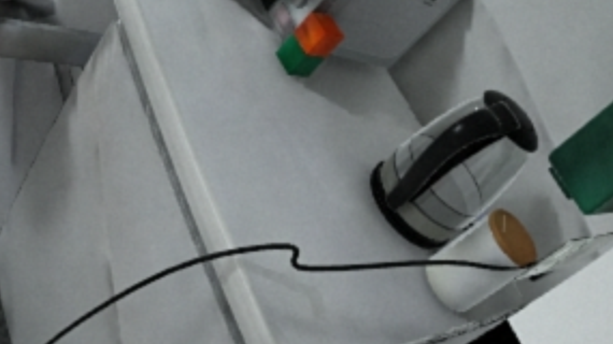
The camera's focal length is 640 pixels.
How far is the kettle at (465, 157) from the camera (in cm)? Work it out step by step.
True size ≈ 23.4 cm
Edges: (400, 214), (522, 109)
Size in pixels = sqrt((522 - 400)^2 + (214 - 109)^2) = 161 px
Depth = focal length * true size / size in pixels = 640 * 23.4 / 161 = 93.0 cm
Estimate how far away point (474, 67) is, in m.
1.160
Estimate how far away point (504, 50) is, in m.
1.118
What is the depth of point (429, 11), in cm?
113.8
